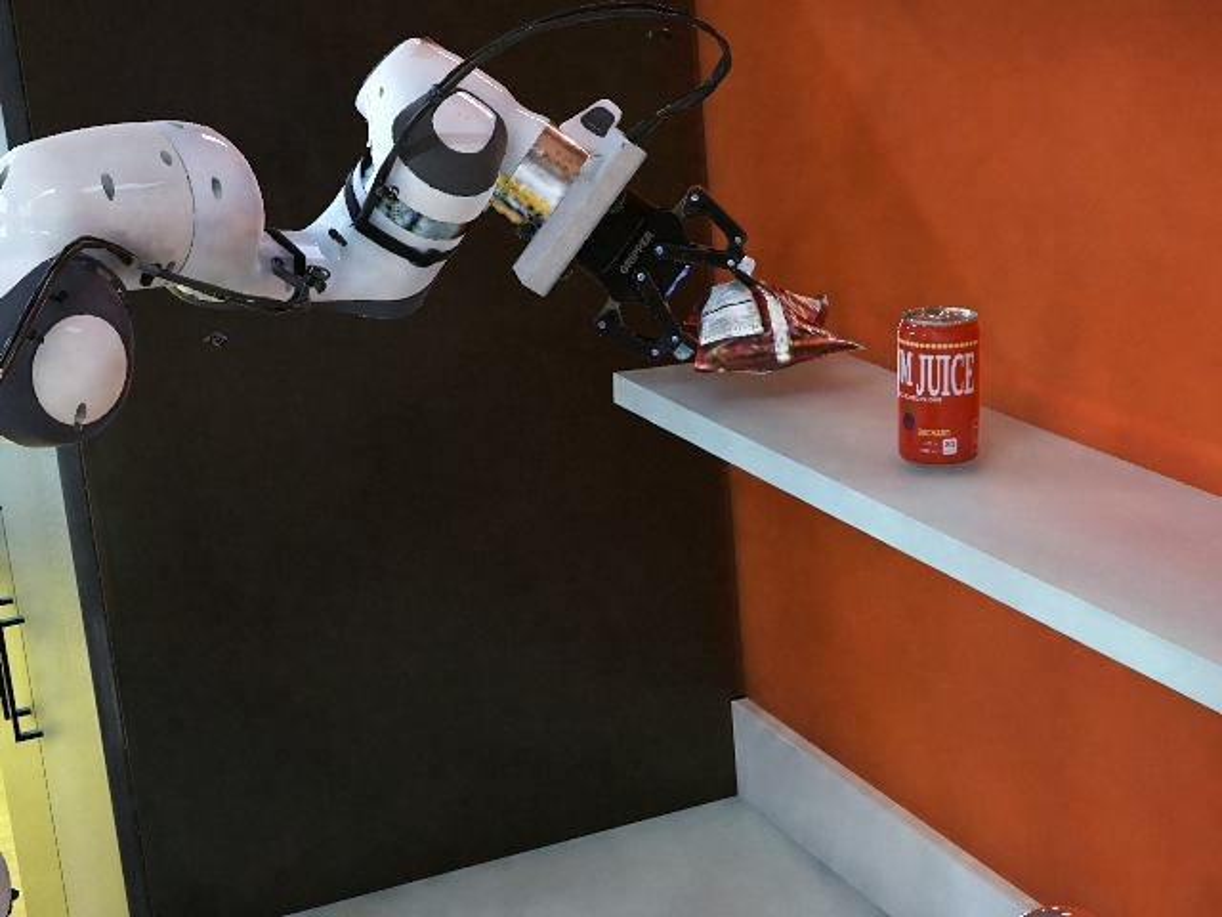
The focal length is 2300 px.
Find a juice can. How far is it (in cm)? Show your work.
Position in the image: (942, 411)
Endpoints: (939, 308), (939, 469)
Size in the image = 469 - 308 = 161 px
True size: about 11.5 cm
Distance from the camera = focal length * true size / size in the image = 2300 * 11.5 / 161 = 164.3 cm
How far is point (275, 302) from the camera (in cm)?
149.5
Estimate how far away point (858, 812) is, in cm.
206.1
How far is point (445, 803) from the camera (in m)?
2.18
